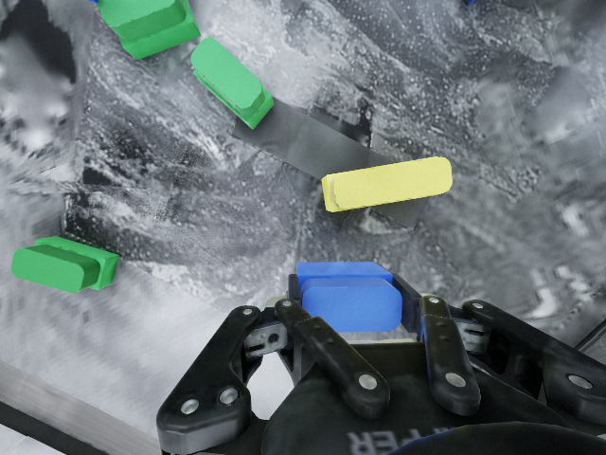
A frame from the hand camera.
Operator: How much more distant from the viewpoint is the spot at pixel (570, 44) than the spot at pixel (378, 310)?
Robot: The gap is 3.4 inches.
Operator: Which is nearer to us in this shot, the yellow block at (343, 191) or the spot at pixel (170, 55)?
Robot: The nearer one is the yellow block at (343, 191).
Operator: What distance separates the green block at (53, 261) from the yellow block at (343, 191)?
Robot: Roughly 9.8 inches.
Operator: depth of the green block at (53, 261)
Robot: I'd estimate 8.0 inches.
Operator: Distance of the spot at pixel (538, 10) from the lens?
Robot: Roughly 8.8 inches.
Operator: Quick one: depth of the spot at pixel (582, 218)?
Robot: Somewhere near 9.7 inches.
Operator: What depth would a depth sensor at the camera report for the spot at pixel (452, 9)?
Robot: Somewhere near 8.7 inches.
